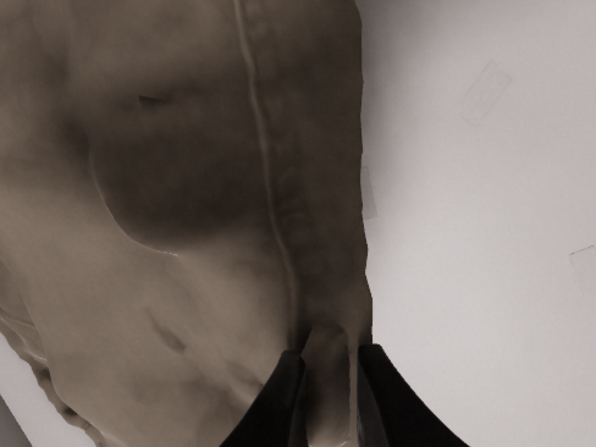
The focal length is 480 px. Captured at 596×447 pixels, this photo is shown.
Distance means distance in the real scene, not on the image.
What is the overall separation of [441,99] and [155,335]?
180 millimetres

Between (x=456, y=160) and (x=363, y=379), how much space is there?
0.574ft

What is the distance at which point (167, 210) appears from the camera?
98mm

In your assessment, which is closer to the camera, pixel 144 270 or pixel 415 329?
pixel 144 270

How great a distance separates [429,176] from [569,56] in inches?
3.28

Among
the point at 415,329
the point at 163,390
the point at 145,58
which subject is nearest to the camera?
the point at 145,58

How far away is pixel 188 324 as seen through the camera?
0.427 feet

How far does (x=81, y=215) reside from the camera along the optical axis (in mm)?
119

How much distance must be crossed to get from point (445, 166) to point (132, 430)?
0.19 meters

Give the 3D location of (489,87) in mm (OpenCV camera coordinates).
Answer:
(93, -66, 232)

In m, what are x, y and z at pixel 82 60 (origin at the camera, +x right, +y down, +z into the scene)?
(-0.041, -0.031, 0.096)

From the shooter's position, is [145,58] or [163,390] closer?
[145,58]

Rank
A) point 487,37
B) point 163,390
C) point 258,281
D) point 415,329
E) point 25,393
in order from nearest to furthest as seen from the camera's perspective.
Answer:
point 258,281 → point 163,390 → point 487,37 → point 415,329 → point 25,393

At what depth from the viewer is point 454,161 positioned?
0.25m

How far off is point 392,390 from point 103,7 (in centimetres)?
9.0

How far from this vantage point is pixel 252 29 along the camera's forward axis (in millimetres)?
91

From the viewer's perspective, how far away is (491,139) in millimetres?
240

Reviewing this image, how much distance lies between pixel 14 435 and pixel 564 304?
1.393 ft

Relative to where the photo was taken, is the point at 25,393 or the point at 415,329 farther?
the point at 25,393

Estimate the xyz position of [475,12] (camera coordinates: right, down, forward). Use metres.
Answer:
(0.083, -0.098, 0.225)

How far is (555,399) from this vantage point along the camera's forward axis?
0.28 metres

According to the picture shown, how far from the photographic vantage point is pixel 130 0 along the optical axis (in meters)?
0.09

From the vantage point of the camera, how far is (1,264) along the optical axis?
0.32m
